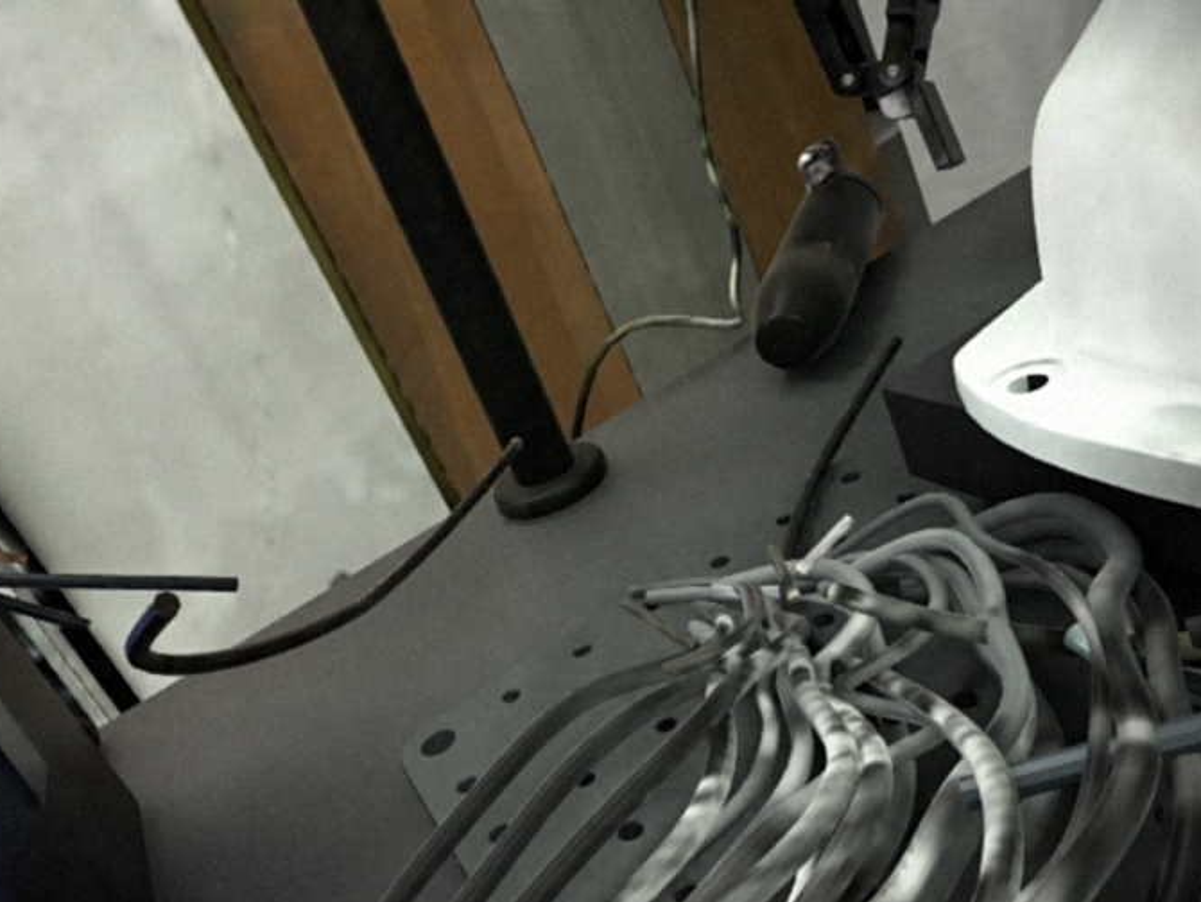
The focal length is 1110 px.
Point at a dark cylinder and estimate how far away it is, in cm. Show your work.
Pixel: (834, 260)
Endpoints: (779, 245), (863, 271)
Size in pixels = √((863 − 779)² + (271 − 245)²) = 88 px
Physical size ≈ 3.8 cm
Depth = focal length × physical size / size in pixels = 1110 × 3.8 / 88 = 47.9 cm
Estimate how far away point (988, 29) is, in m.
0.87
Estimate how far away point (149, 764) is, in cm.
42.7
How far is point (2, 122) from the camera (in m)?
1.20
